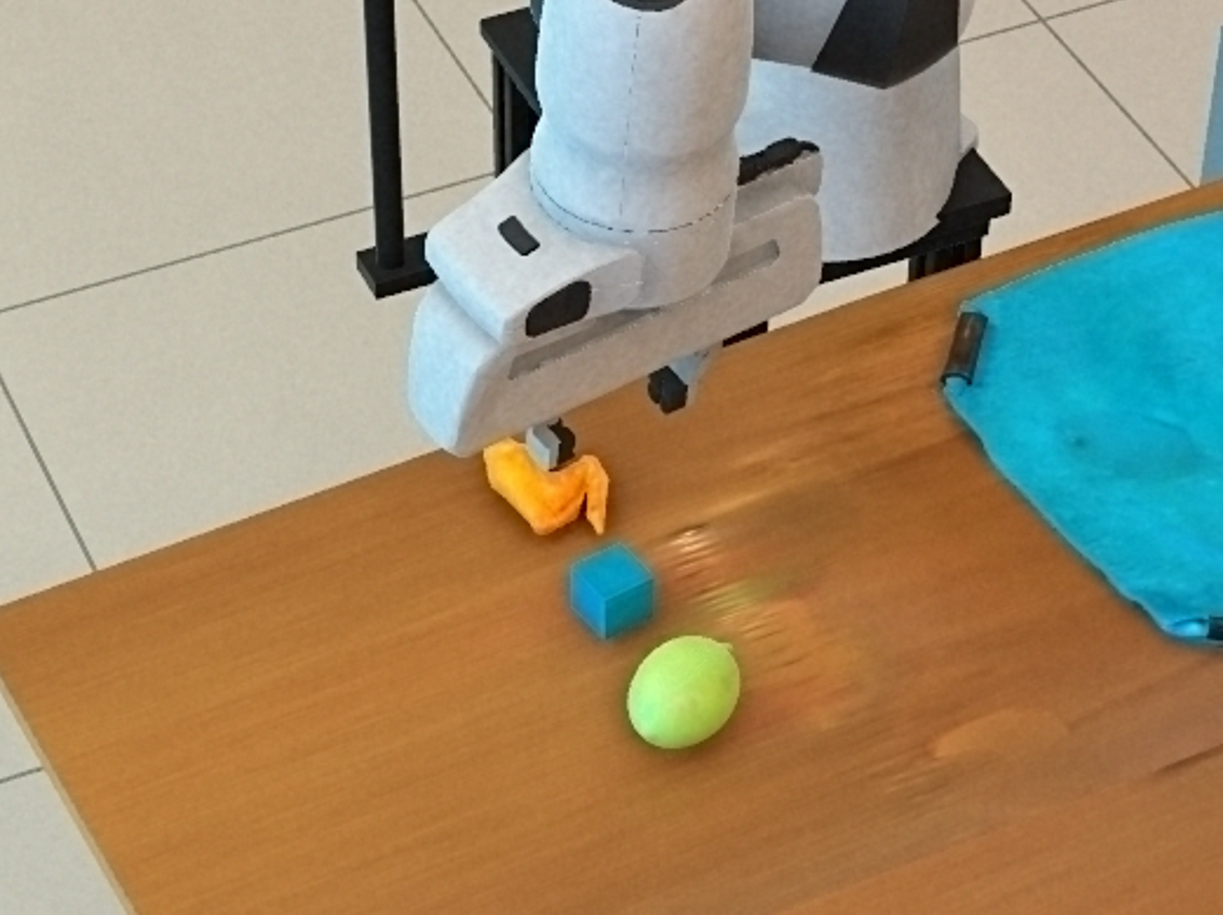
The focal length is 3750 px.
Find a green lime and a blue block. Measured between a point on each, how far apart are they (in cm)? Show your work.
Green lime: pixel (705, 669), depth ≈ 169.2 cm
Blue block: pixel (620, 597), depth ≈ 175.3 cm
Gap in the image plane ≈ 4.7 cm
Depth gap = 175.3 - 169.2 = 6.1 cm
Straight-line distance = √(gap in the image plane² + depth gap²) = √(4.7² + 6.1²) = 7.7 cm
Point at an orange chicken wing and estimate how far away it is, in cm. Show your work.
Position in the image: (543, 489)
Edges: (490, 481), (605, 498)
Span in the image = √((605 - 490)² + (498 - 481)²) = 116 px
Real span ≈ 5.6 cm
Depth = focal length · real span / span in the image = 3750 · 5.6 / 116 = 181.0 cm
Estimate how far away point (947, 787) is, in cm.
169.5
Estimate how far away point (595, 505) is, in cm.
182.1
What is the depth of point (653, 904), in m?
1.648
